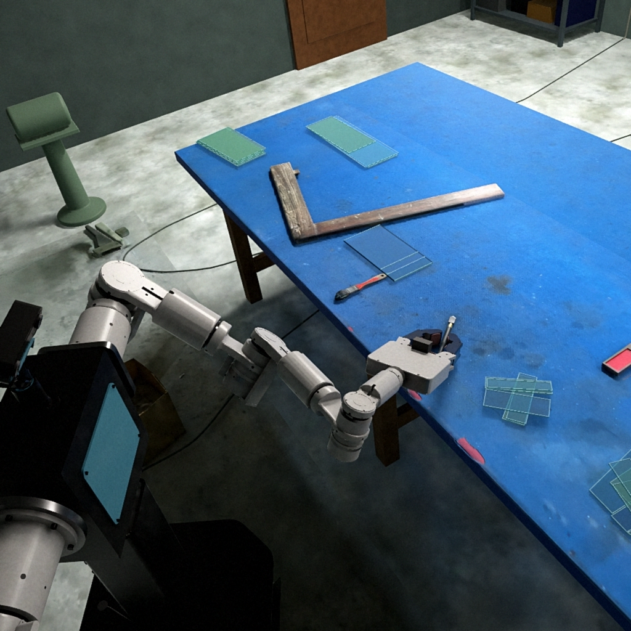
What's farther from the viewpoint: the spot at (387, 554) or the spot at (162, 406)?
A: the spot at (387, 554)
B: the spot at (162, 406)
B: the spot at (162, 406)

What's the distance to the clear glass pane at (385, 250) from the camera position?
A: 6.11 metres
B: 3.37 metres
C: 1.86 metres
C: 1.86 metres

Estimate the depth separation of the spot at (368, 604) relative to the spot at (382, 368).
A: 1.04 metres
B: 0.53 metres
B: 0.53 metres

